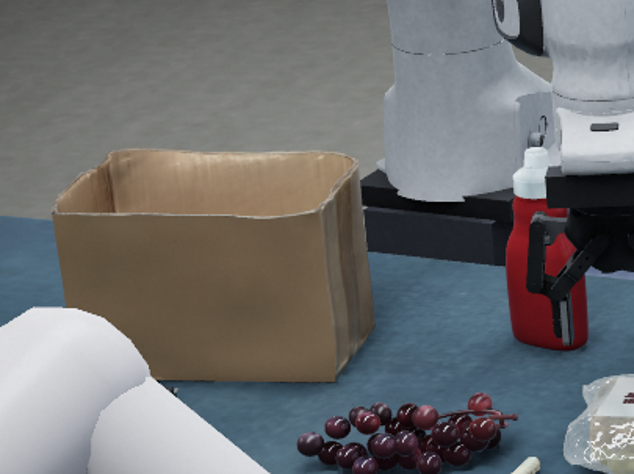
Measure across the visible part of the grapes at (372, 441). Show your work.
Actual size ~ 16.3 cm
Edge pixels: (297, 449), (500, 430)
Size in the image = sqrt((500 - 297)**2 + (449 - 430)**2) = 204 px
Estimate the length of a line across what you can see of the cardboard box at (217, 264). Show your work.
Actual size ~ 26.3 cm
Edge pixels: (59, 264), (369, 264)
Size in the image = 369 - 59 = 310 px
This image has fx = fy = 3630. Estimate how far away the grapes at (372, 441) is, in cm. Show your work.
Distance = focal length * actual size / size in the image = 3630 * 16.3 / 204 = 290.0 cm
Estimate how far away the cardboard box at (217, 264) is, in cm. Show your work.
Distance = focal length * actual size / size in the image = 3630 * 26.3 / 310 = 308.0 cm
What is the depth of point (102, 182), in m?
3.13
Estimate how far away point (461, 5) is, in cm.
335.6
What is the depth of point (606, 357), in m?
3.04
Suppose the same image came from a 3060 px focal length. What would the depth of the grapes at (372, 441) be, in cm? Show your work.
Distance = focal length * actual size / size in the image = 3060 * 16.3 / 204 = 244.5 cm
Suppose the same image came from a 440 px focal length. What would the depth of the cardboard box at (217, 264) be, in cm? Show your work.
Distance = focal length * actual size / size in the image = 440 * 26.3 / 310 = 37.3 cm
